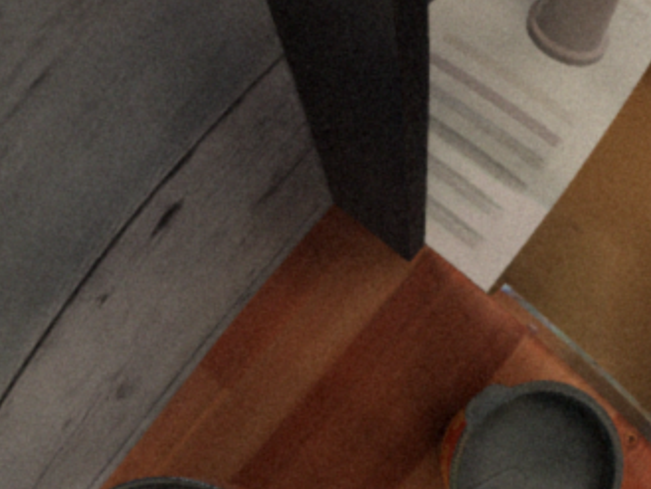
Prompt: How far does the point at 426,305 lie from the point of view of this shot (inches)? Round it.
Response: Maybe 9 in.

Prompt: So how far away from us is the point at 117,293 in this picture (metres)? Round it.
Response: It's roughly 0.14 m from the lens.

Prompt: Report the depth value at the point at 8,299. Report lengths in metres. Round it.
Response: Estimated at 0.10 m.

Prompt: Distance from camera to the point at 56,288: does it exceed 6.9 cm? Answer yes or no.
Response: yes

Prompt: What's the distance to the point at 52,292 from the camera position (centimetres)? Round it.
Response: I'd estimate 12 cm.

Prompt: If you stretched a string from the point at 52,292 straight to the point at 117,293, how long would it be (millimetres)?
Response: Best guess: 28 mm.

